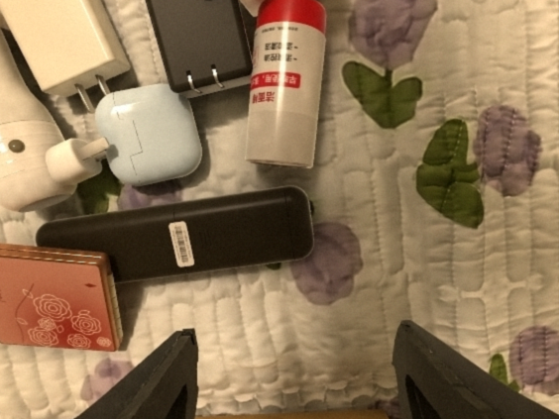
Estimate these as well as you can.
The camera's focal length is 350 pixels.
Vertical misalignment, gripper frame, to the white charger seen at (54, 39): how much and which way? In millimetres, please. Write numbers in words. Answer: Up by seventy-three millimetres.
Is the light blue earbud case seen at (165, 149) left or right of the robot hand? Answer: Left.
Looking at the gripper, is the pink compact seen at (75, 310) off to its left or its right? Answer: Left.
